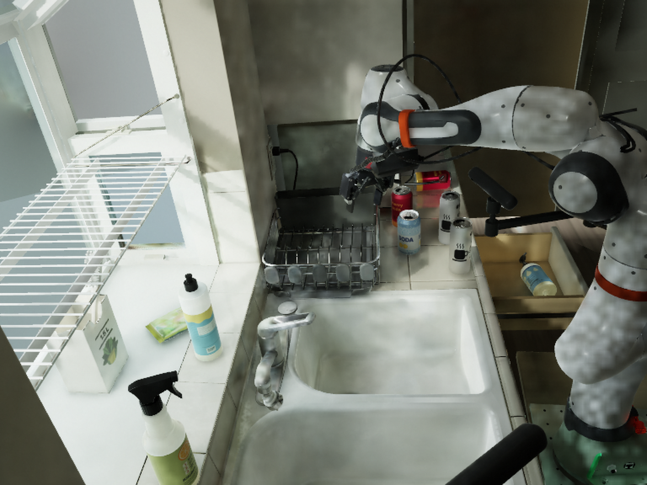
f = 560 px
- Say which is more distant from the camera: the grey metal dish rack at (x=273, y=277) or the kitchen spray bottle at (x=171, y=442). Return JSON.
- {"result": "grey metal dish rack"}
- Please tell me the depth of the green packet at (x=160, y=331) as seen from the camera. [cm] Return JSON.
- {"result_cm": 126.9}
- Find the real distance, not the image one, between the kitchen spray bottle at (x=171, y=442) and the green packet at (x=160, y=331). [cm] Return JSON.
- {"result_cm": 42.5}
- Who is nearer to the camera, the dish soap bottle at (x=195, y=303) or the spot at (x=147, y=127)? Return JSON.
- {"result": "dish soap bottle at (x=195, y=303)"}
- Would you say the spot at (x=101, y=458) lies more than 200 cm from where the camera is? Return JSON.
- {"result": false}
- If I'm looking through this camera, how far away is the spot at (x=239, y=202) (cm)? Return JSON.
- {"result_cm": 140.5}
